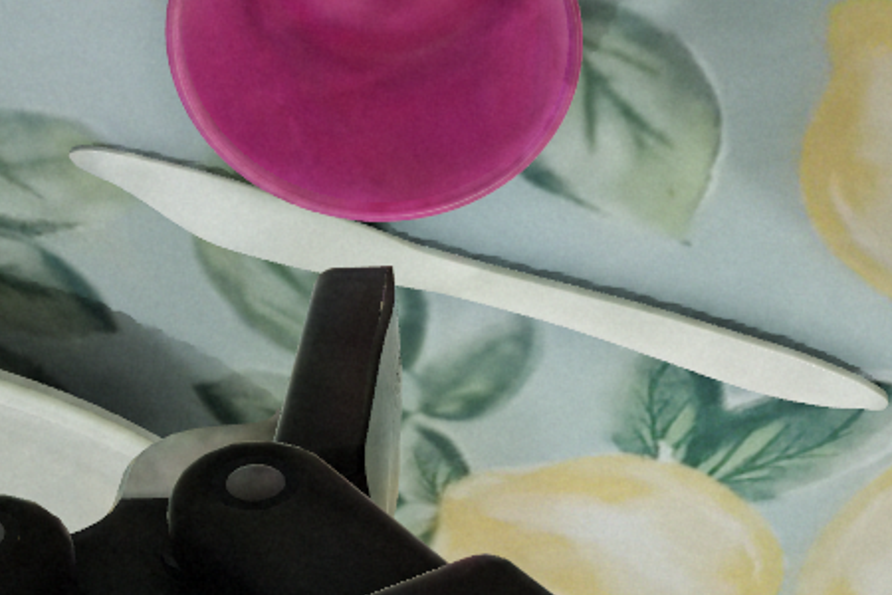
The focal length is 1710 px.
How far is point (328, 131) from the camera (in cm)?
26.8
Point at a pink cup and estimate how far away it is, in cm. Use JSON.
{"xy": [448, 46], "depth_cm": 27.7}
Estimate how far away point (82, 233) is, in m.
0.302
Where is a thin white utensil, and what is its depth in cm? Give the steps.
Pixel: (242, 217)
Edges: (83, 169), (880, 410)
Apparent size = √((880 - 83)² + (410 - 169)²) = 833 px
Real size ≈ 15.7 cm
Depth = focal length · real size / apparent size = 1710 · 15.7 / 833 = 32.2 cm
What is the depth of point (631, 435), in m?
0.341
